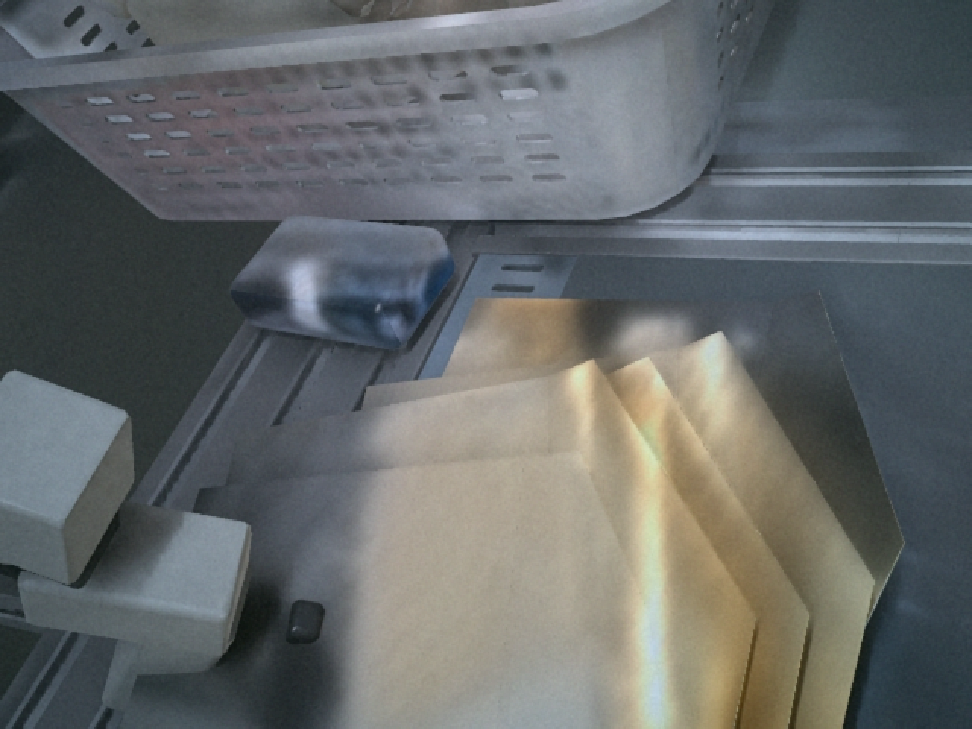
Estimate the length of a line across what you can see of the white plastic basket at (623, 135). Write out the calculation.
Real span: about 29.3 cm
Edges: (26, 110), (730, 110)
Apparent span = 730 - 26 = 704 px
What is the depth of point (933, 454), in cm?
33.1
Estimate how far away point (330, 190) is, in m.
0.475
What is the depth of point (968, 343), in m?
0.354
